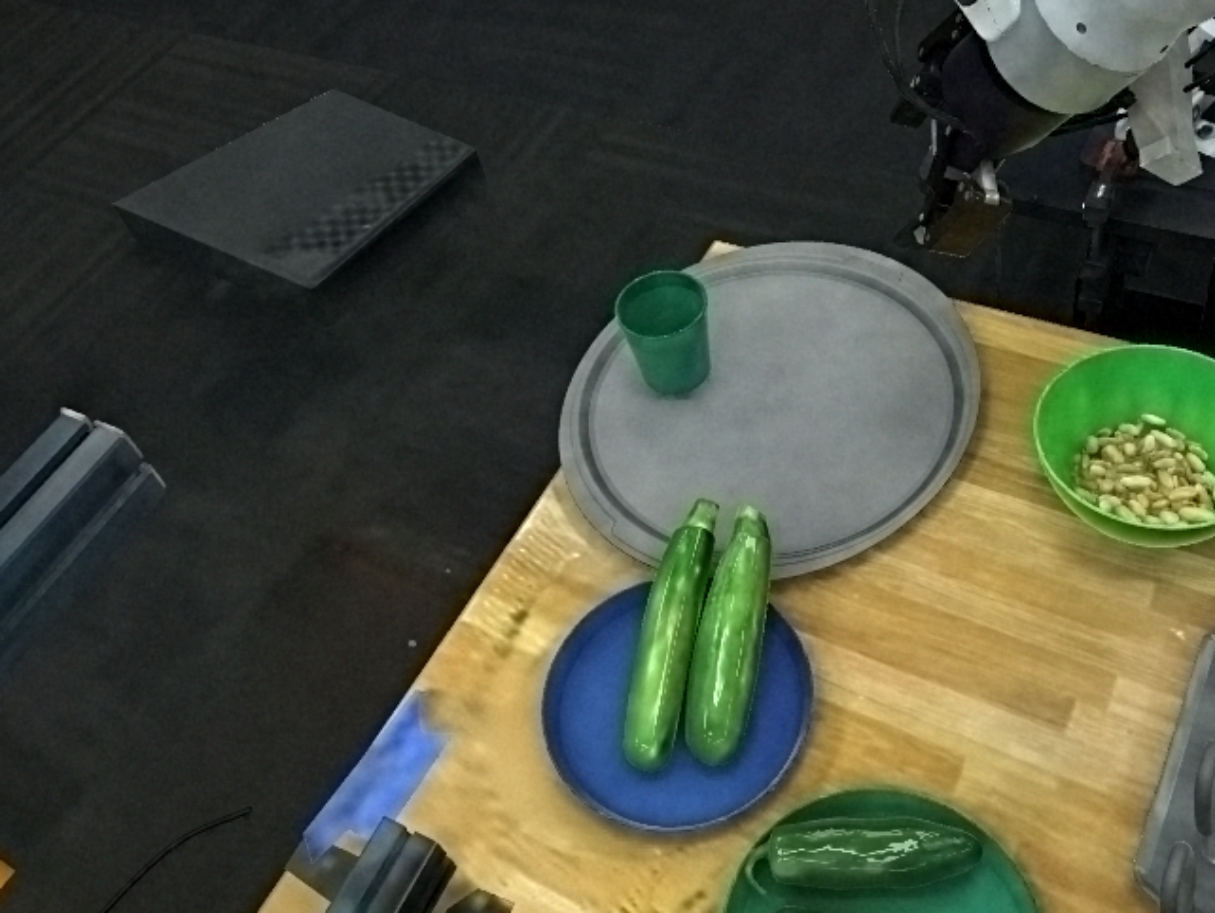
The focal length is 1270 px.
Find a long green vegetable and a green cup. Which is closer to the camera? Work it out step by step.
Long green vegetable: pixel (716, 644), depth ≈ 83.2 cm
Green cup: pixel (657, 302), depth ≈ 105.6 cm
Comparison: 83.2 < 105.6
Closer: long green vegetable
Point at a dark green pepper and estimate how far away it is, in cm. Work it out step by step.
Position in the image: (894, 849)
Edges: (746, 861), (982, 846)
Span in the image = √((982 − 746)² + (861 − 846)²) = 236 px
True span ≈ 13.8 cm
Distance = focal length × true span / span in the image = 1270 × 13.8 / 236 = 74.3 cm
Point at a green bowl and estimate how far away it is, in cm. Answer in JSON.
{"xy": [1115, 396], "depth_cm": 93.2}
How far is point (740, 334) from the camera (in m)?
1.084
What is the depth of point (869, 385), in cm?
102.0
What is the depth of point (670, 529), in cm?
96.2
